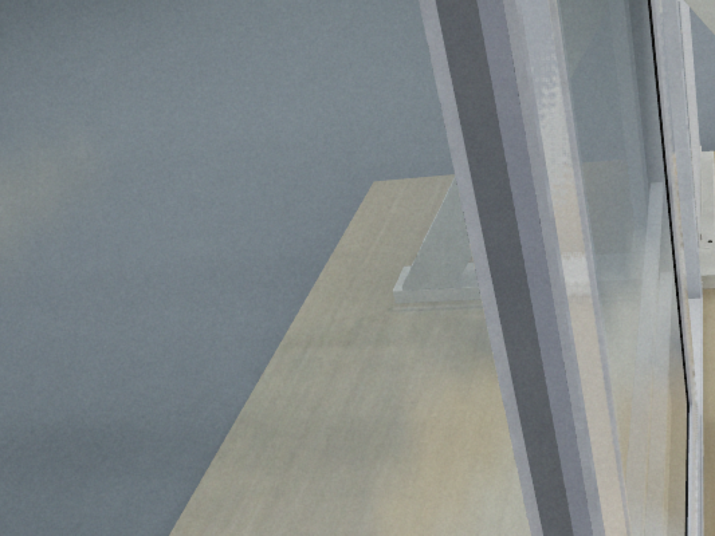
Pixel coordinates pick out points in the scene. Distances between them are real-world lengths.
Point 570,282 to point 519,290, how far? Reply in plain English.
Somewhere around 2.2 cm.

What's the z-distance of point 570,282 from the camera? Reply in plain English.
Its depth is about 37.5 cm.

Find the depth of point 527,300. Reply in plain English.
36.9 cm from the camera.

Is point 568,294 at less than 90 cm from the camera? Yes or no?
yes

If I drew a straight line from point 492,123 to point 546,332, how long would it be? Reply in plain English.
Around 8.6 cm, point to point.

